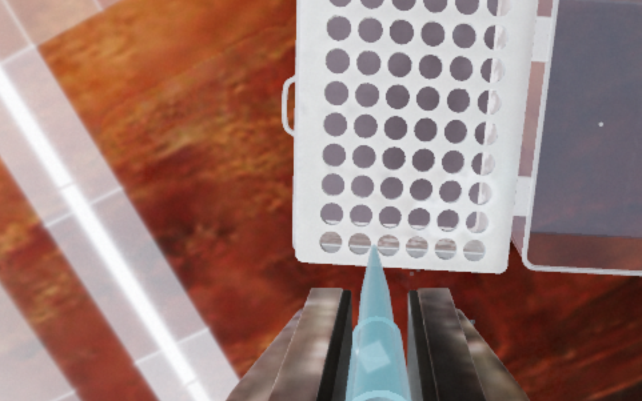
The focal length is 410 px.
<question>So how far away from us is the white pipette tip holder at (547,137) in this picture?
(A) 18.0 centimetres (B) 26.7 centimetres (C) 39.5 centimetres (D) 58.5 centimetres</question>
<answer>A</answer>
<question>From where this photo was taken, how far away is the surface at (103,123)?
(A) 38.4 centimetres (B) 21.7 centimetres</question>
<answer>B</answer>
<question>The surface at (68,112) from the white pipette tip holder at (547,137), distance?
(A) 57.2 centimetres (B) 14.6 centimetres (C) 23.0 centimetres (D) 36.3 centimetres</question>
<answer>C</answer>
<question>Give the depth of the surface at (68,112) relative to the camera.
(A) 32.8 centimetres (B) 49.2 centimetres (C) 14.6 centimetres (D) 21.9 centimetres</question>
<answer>D</answer>
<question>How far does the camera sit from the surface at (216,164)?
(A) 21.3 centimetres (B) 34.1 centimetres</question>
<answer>A</answer>
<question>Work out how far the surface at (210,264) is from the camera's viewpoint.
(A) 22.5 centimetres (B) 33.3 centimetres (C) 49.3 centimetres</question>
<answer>A</answer>
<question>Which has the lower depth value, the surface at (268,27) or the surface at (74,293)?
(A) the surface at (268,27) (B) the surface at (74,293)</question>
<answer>A</answer>
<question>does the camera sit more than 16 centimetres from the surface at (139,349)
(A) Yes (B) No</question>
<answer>A</answer>
